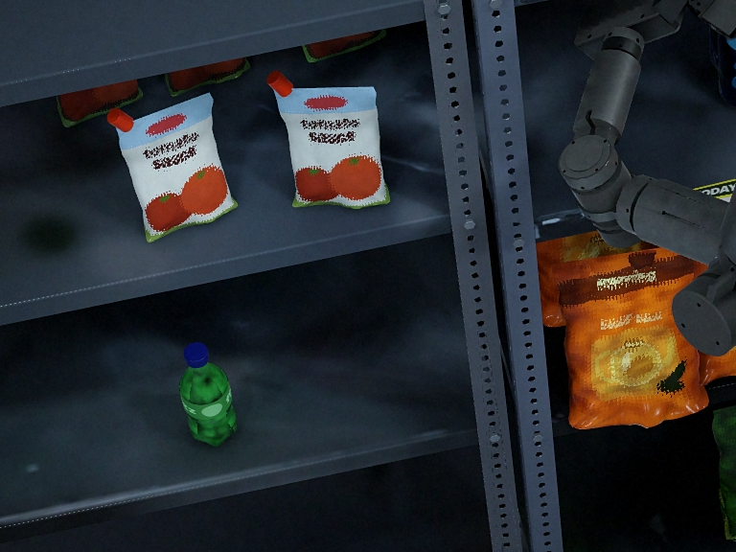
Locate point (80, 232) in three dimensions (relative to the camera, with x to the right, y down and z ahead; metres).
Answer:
(-0.319, -0.048, 3.117)

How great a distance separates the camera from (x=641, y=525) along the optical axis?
3.74 meters

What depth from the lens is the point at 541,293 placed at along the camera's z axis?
348.4 cm

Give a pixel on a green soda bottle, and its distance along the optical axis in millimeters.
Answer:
[203,394], 3333 millimeters

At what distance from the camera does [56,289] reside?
3069 mm

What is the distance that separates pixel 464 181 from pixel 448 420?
0.47 m

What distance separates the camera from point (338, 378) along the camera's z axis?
346.4cm

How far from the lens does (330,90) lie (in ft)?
9.77

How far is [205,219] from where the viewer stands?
309.8 centimetres

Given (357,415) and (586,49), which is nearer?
(586,49)

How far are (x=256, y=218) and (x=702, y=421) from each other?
975 millimetres

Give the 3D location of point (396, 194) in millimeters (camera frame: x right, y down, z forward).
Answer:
(31, -91, 3104)

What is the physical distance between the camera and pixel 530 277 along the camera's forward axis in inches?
124.53

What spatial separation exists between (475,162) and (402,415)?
50.5 centimetres

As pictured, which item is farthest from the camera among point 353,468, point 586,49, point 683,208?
point 353,468

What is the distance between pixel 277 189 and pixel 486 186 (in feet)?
1.96

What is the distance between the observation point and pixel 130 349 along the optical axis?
3525mm

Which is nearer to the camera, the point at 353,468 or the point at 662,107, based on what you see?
the point at 662,107

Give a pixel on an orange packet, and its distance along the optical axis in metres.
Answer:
(619,344), 3.326 metres
